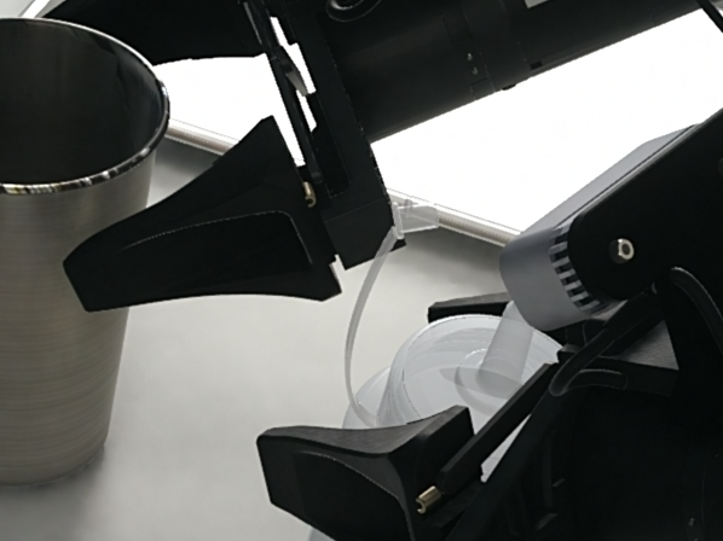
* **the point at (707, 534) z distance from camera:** 1016 mm
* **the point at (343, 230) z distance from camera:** 1191 mm
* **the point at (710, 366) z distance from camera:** 999 mm
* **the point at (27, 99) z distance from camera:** 1291 mm
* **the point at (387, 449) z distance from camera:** 1038 mm
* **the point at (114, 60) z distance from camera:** 1273 mm
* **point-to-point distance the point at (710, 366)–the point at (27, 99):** 353 mm
